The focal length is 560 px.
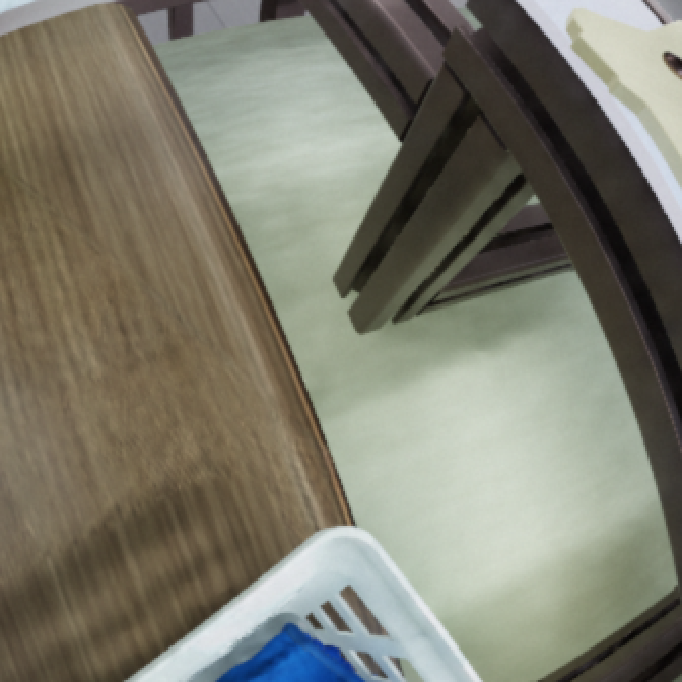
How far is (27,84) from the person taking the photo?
0.19 meters

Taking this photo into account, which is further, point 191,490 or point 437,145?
point 437,145

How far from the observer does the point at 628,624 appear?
312mm

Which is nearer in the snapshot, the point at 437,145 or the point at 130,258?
the point at 130,258

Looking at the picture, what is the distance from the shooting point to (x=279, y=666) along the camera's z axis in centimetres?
11.3

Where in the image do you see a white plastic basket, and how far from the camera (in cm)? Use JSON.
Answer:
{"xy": [404, 614], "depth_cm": 10.5}

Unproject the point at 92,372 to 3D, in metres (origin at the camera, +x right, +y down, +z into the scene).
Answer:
(-0.075, 0.008, 0.157)

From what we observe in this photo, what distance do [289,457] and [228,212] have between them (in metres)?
0.09

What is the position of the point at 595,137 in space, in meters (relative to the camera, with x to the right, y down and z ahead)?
(0.067, -0.054, 0.129)

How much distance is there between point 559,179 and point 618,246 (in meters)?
0.02

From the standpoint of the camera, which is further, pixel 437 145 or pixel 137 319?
pixel 437 145

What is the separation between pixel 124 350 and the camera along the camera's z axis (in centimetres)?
16.2

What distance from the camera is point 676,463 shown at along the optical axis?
0.13 metres

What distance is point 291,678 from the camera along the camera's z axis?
11.7 centimetres

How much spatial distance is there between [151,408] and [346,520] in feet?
0.22

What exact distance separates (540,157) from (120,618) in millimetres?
180

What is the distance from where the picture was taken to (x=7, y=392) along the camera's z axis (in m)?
0.15

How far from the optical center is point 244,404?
0.17m
